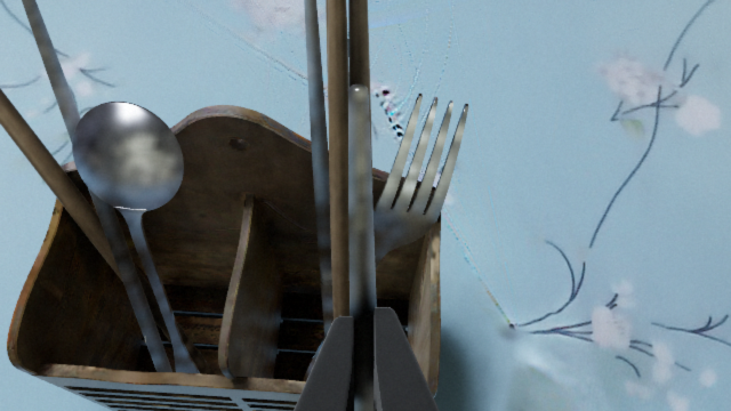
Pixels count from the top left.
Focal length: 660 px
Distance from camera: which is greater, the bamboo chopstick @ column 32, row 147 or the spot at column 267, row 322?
spot at column 267, row 322

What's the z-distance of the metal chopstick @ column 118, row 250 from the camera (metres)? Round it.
0.25

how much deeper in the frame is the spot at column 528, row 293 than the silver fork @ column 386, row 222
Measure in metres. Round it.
0.13

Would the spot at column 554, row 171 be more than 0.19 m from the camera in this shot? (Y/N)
Y

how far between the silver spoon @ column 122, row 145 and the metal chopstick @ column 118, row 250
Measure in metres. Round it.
0.06

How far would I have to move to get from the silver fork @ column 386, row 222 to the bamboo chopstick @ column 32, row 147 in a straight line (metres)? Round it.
0.13

